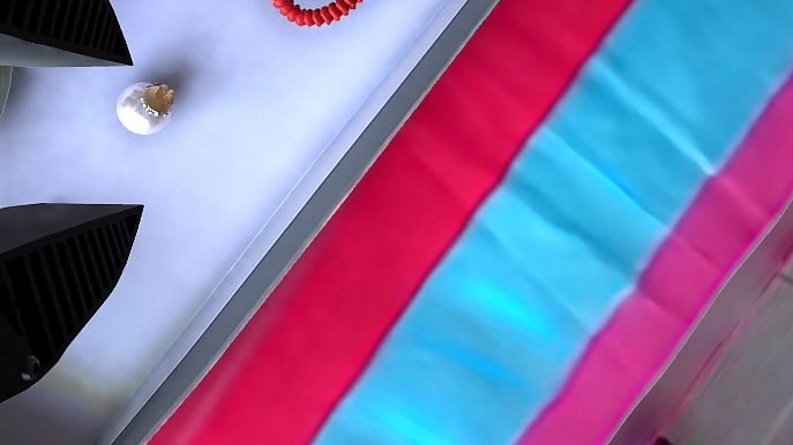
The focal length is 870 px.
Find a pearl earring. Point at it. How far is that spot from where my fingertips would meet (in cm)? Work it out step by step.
Where the fingertips would meet: at (77, 135), depth ≈ 18.0 cm
Pearl earring: at (142, 119), depth ≈ 23.1 cm
Forward = object depth - fingertip depth = 23.1 - 18.0 = 5.1 cm
Right of the fingertips ≈ -0.4 cm
Down from the fingertips ≈ -0.6 cm
Straight-line distance = sqrt(forward^2 + right^2 + down^2) = sqrt(5.1^2 + (-0.4)^2 + (-0.6)^2) = 5.2 cm
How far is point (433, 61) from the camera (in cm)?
24.6
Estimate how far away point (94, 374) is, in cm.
25.5
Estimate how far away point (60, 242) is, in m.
0.149
